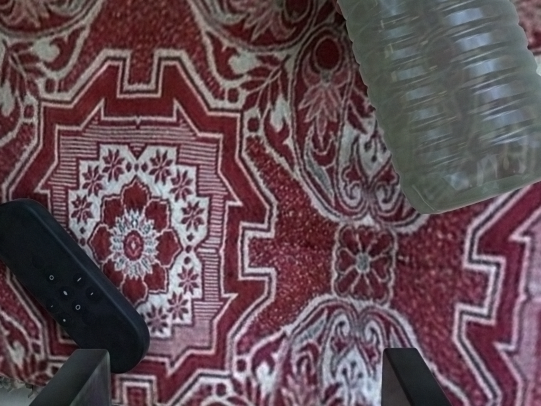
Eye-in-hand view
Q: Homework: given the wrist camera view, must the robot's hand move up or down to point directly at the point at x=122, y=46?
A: up
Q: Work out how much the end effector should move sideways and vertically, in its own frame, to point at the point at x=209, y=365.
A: 2.9 centimeters to the left, 8.2 centimeters down
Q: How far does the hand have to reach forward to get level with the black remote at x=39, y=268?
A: 18.8 centimeters
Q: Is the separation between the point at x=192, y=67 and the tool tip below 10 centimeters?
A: no
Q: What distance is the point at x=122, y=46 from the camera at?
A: 33.1 centimeters
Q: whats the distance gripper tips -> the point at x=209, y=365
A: 21.9 centimeters
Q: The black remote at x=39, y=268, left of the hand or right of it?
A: left
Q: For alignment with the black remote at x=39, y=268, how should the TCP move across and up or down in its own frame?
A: 11.7 centimeters to the left, 2.3 centimeters down
